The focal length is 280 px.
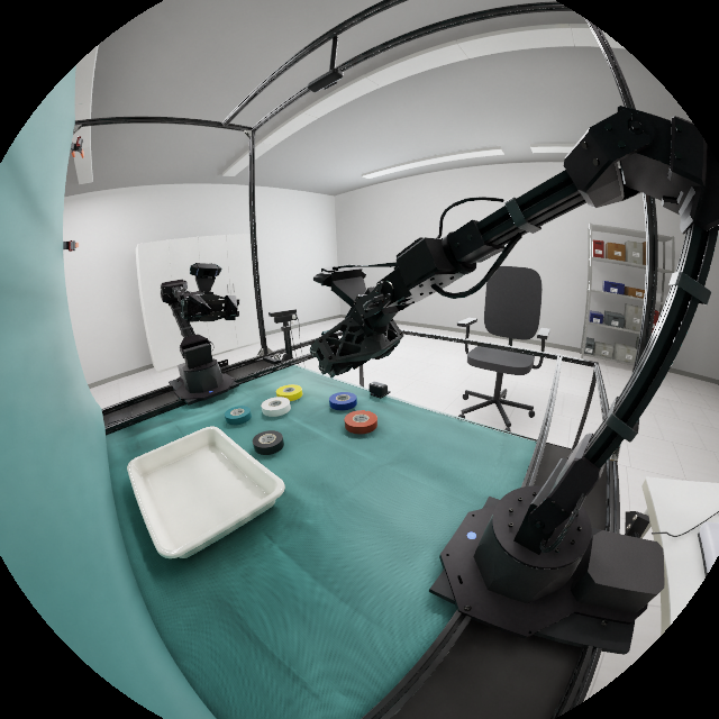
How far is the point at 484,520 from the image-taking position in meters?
0.320

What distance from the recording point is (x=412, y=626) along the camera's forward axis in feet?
0.677

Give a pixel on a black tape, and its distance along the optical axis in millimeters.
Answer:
[264,448], 525 millimeters

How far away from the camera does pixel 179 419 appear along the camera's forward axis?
2.176 ft

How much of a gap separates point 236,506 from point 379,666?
0.325 meters

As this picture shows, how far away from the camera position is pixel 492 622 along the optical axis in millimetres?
177

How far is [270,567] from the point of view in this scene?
287 mm

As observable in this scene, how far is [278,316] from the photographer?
1024 mm

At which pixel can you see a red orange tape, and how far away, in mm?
[365, 416], 639 mm

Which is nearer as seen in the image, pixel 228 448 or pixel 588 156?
pixel 588 156

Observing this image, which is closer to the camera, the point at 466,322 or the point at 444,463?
the point at 444,463

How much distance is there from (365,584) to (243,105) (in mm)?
1281

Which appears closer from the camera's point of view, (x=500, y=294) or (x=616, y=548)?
(x=616, y=548)

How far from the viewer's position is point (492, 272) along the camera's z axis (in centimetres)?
23.0

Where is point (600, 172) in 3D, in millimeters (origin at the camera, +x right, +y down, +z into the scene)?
(151, -117, 102)

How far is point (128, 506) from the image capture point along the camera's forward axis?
34.5cm

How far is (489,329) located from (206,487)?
2155 millimetres

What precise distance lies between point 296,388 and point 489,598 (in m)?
0.704

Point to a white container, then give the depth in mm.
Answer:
(214, 473), 463 mm

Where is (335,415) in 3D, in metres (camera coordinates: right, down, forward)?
(-0.060, 0.138, 0.688)
